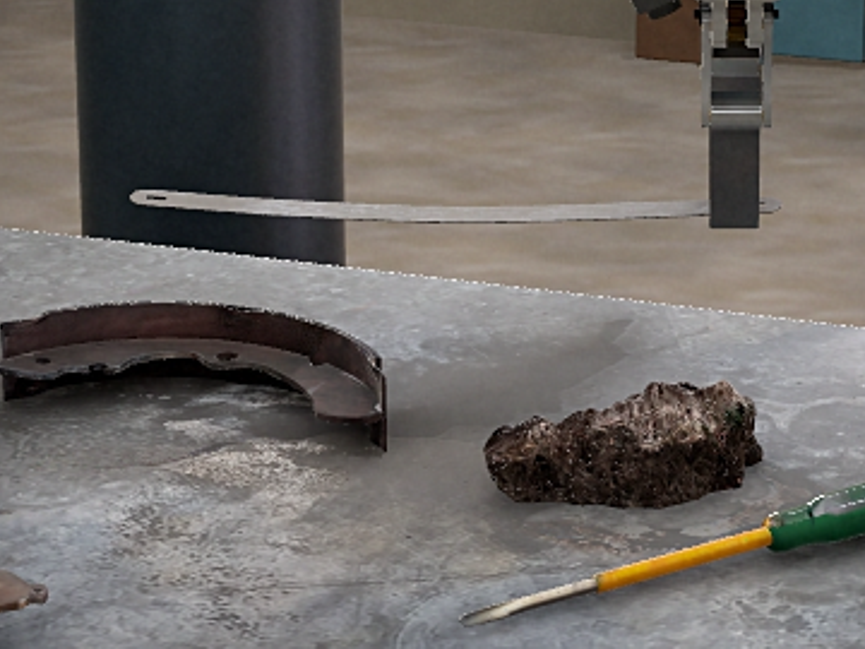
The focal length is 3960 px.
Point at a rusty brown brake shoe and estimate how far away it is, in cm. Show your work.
Pixel: (229, 354)
Edge pixels: (0, 336), (386, 388)
Size in pixels = √((386 − 0)² + (388 − 336)²) = 389 px
Real size ≈ 19.3 cm
Depth = focal length × real size / size in pixels = 3960 × 19.3 / 389 = 196.5 cm
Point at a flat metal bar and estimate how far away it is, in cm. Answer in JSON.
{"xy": [239, 203], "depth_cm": 193.6}
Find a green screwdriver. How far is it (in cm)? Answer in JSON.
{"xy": [806, 520], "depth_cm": 172.3}
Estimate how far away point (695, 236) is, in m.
3.77
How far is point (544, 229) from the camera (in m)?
3.79
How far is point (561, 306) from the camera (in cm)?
203.0
